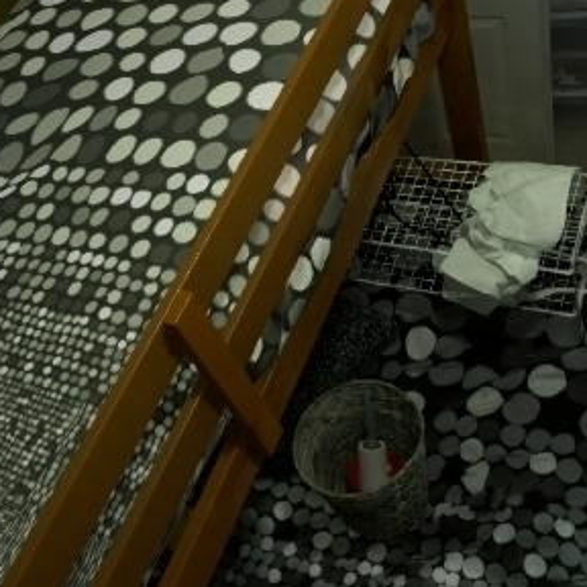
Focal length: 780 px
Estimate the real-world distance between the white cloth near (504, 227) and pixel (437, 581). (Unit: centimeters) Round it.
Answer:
approximately 75 cm
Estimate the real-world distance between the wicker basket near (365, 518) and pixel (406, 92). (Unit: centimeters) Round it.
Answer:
approximately 87 cm
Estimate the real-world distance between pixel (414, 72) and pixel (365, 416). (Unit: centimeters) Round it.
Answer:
approximately 73 cm
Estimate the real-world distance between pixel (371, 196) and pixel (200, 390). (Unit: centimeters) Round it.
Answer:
approximately 57 cm
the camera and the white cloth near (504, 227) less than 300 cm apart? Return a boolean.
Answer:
true
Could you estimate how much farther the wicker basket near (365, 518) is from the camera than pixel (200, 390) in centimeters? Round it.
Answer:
approximately 62 cm
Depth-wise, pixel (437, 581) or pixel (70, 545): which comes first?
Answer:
pixel (70, 545)
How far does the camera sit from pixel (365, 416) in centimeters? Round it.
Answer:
approximately 172 cm
